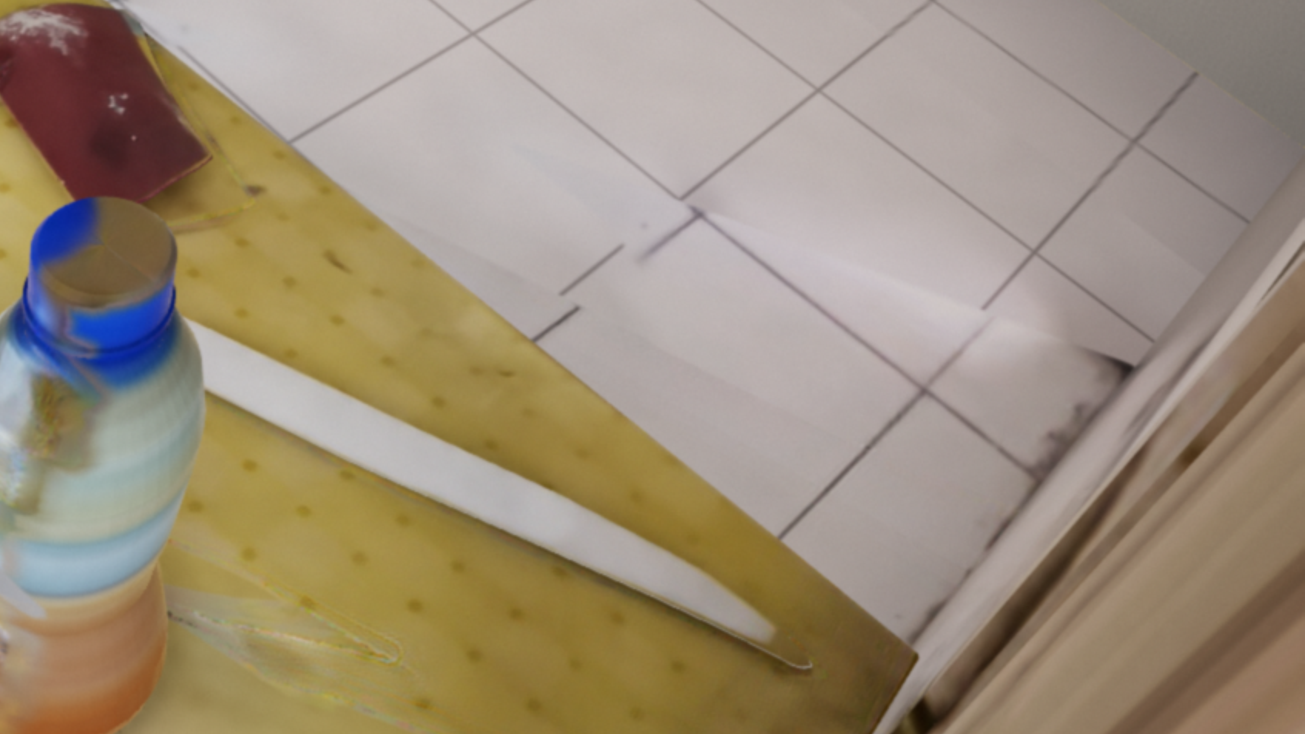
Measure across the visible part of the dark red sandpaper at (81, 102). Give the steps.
Real size ≈ 6.3 cm
Endpoints: (29, 135), (154, 58)
Size in pixels = √((154 − 29)² + (135 − 58)²) = 147 px
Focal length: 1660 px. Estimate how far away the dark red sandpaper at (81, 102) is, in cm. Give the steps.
Distance = focal length × real size ÷ size in pixels = 1660 × 6.3 ÷ 147 = 71.1 cm
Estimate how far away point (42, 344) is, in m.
0.39
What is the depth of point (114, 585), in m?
0.44
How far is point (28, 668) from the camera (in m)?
0.46
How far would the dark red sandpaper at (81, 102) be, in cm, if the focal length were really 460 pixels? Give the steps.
Distance = focal length × real size ÷ size in pixels = 460 × 6.3 ÷ 147 = 19.7 cm
